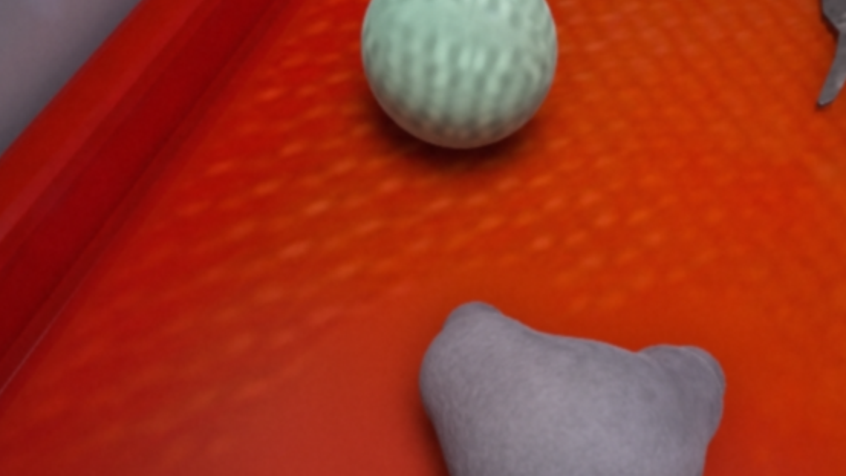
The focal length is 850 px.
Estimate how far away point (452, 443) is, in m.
0.134
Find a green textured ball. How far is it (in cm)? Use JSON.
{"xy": [433, 77], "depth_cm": 16.3}
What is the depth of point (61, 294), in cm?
16.0
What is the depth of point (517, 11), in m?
0.165
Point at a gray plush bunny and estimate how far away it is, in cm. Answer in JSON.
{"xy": [603, 443], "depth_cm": 12.6}
